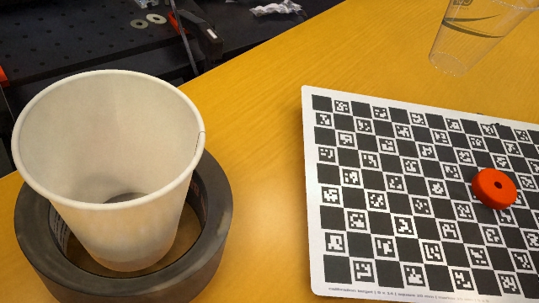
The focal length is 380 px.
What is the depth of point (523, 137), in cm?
40.0
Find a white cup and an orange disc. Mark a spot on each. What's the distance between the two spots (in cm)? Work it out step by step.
White cup: pixel (126, 122), depth ≈ 23.9 cm
Orange disc: pixel (498, 191), depth ≈ 33.5 cm
Offset in the image plane ≈ 29.4 cm
Depth offset = 33.5 − 23.9 = 9.6 cm
Distance = √(offset in the image plane² + depth offset²) = √(29.4² + 9.6²) = 30.9 cm
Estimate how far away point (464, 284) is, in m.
0.287
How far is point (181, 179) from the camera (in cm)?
17.8
